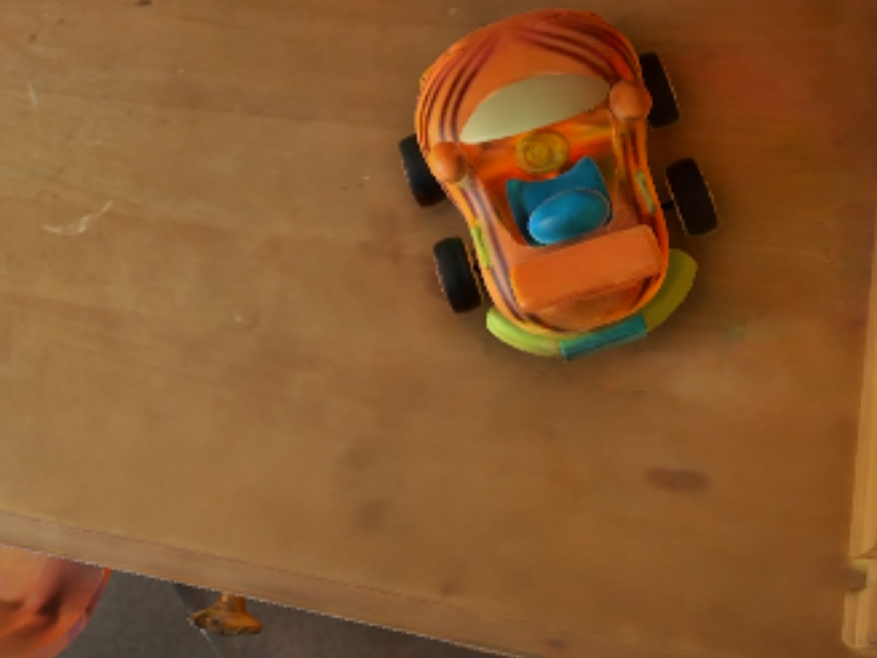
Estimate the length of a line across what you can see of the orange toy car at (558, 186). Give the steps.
Real size ≈ 12.0 cm
Edge pixels: (502, 18), (612, 347)
Size in pixels = √((612 − 502)² + (347 − 18)²) = 347 px
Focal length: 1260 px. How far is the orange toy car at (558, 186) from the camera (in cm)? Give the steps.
Depth = focal length × real size / size in pixels = 1260 × 12.0 / 347 = 43.6 cm
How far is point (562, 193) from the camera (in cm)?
41.2
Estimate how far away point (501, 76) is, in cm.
42.7
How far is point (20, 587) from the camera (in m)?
0.824
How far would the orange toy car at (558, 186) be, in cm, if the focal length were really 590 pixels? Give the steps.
Depth = focal length × real size / size in pixels = 590 × 12.0 / 347 = 20.4 cm
